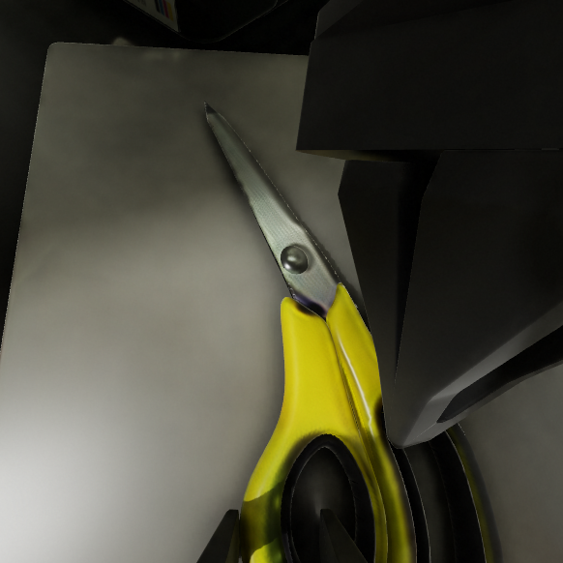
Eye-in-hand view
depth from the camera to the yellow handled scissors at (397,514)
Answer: 2.7 inches
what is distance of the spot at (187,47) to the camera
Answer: 7.7 inches
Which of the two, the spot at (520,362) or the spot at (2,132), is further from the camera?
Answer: the spot at (2,132)
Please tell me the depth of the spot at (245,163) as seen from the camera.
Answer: 4.9 inches
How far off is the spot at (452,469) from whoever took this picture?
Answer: 3.1 inches
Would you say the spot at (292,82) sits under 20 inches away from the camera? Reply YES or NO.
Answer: YES
